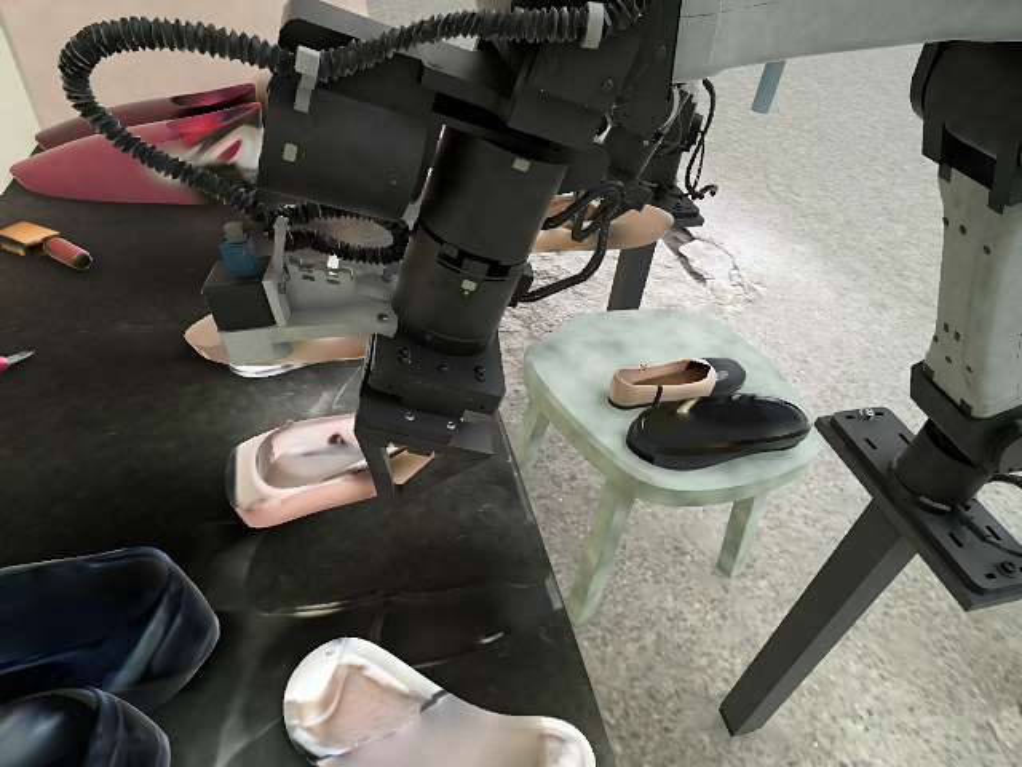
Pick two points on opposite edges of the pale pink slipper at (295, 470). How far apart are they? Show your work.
True size ≈ 7.8 cm
Edges: (283, 426), (308, 514)
Size in the image = √((308 - 283)² + (514 - 426)²) = 91 px
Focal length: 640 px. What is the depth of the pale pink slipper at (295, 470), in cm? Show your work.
Depth = focal length × true size / size in the image = 640 × 7.8 / 91 = 54.9 cm
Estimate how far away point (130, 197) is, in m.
0.865
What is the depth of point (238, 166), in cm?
86.3
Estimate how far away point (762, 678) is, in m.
0.816
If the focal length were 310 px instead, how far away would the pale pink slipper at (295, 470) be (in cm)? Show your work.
Depth = focal length × true size / size in the image = 310 × 7.8 / 91 = 26.6 cm
